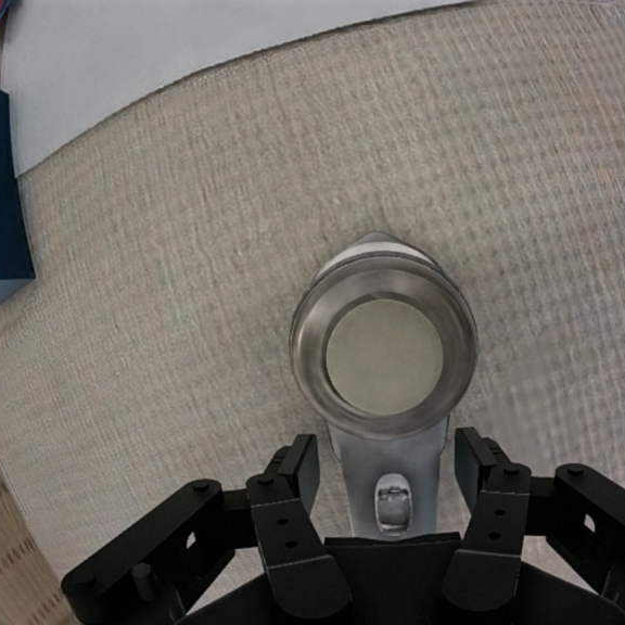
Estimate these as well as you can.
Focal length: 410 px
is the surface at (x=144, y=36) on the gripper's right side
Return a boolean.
False
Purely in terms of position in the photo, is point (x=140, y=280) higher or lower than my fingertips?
Higher
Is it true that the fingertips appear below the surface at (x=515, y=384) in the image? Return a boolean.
True
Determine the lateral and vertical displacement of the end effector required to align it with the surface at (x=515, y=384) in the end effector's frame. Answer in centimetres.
7.2 centimetres right, then 1.1 centimetres up
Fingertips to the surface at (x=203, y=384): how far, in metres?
0.120 metres
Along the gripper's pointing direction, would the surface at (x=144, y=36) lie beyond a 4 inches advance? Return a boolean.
False
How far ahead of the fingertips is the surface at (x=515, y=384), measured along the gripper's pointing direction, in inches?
2.5 inches
